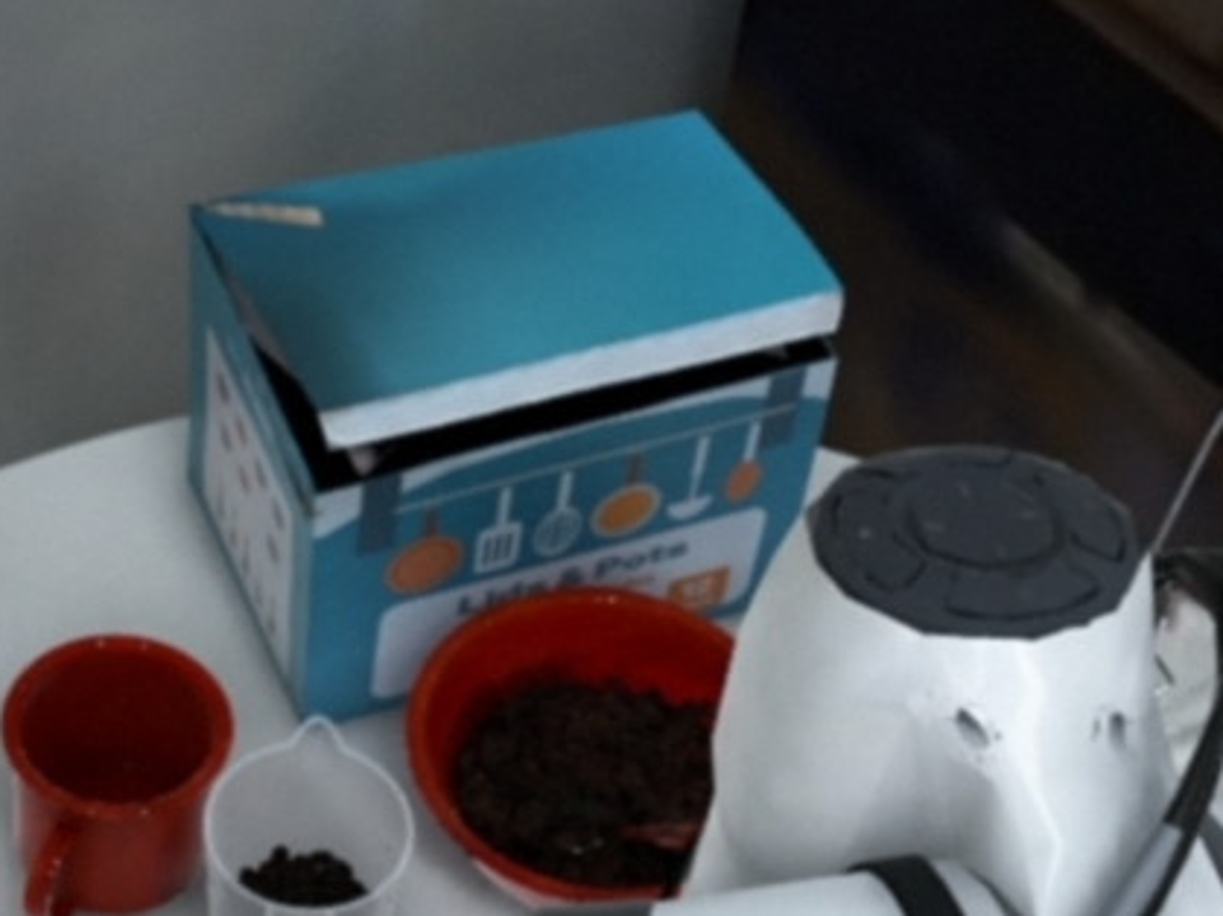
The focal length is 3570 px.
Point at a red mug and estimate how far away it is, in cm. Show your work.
Location: (94, 722)
Endpoints: (104, 636), (141, 912)
Size in the image = √((141 − 104)² + (912 − 636)²) = 278 px
Real size ≈ 11.3 cm
Depth = focal length × real size / size in the image = 3570 × 11.3 / 278 = 145.1 cm
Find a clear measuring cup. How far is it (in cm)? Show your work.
Location: (313, 794)
Endpoints: (210, 900), (396, 890)
Size in the image = √((396 − 210)² + (900 − 890)²) = 186 px
Real size ≈ 7.4 cm
Depth = focal length × real size / size in the image = 3570 × 7.4 / 186 = 142.0 cm
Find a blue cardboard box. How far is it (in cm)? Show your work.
Location: (380, 395)
Endpoints: (471, 152), (553, 589)
Size in the image = √((553 − 471)² + (589 − 152)²) = 445 px
Real size ≈ 18.6 cm
Depth = focal length × real size / size in the image = 3570 × 18.6 / 445 = 149.2 cm
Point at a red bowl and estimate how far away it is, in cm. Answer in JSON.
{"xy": [535, 628], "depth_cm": 151.4}
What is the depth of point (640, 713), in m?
1.523
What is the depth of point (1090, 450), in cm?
205.7
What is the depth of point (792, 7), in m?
2.045
